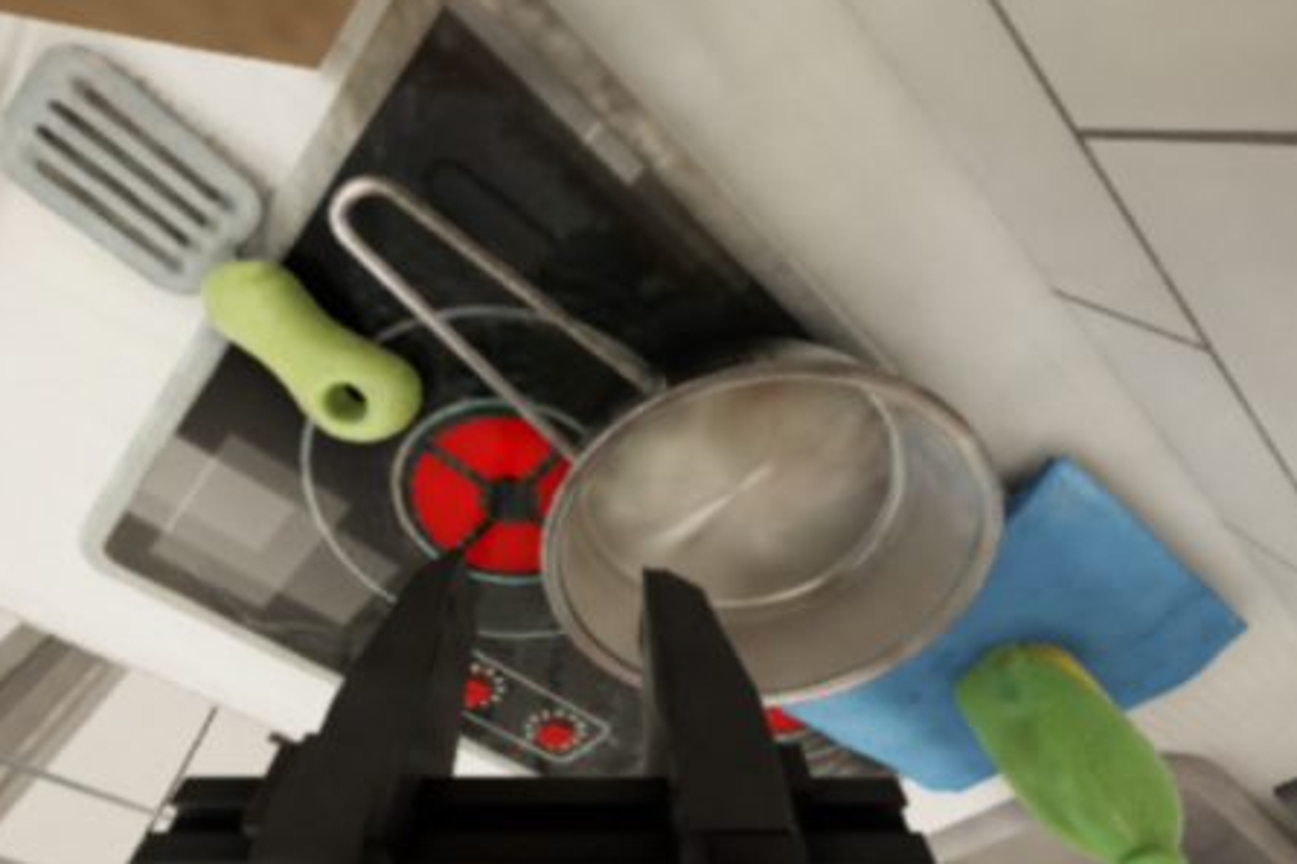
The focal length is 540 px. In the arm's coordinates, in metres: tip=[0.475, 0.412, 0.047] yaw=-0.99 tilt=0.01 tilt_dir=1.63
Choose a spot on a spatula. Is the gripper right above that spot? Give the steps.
Spatula: pixel (298, 336)
Spot straight below the gripper: (565, 531)
Offset right in the picture ~ -0.054 m
Offset up in the picture ~ 0.047 m
Picture right, in the arm's axes = (cos(yaw), sin(yaw)) = (cos(-0.99), sin(-0.99)) = (0.549, -0.836)
Picture up, in the arm's axes = (-sin(yaw), cos(yaw)) = (0.836, 0.549)
Move = offset right * picture right + offset up * picture up = -0.054 * (0.549, -0.836) + 0.047 * (0.836, 0.549) = (0.010, 0.071) m
Target = tip + move = (0.475, 0.412) + (0.010, 0.071) = (0.485, 0.483) m
Distance to move = sqrt(0.010**2 + 0.071**2) = 0.072 m
Lined up (within 0.02 m)? 0.072 >= 0.02, so no
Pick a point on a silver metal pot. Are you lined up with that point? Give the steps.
Silver metal pot: pixel (795, 519)
Spot straight below the gripper: (565, 531)
Offset right in the picture ~ 0.061 m
Offset up in the picture ~ -0.009 m (measured parallel to the ground, though from here the point appears above the landing spot)
Picture right, in the arm's axes = (cos(yaw), sin(yaw)) = (cos(-0.99), sin(-0.99)) = (0.549, -0.836)
Picture up, in the arm's axes = (-sin(yaw), cos(yaw)) = (0.836, 0.549)
Move = offset right * picture right + offset up * picture up = 0.061 * (0.549, -0.836) + (-0.009) * (0.836, 0.549) = (0.026, -0.056) m
Target = tip + move = (0.475, 0.412) + (0.026, -0.056) = (0.501, 0.356) m
Distance to move = sqrt(0.026**2 + (-0.056)**2) = 0.062 m
Lined up (within 0.02 m)? 0.062 >= 0.02, so no
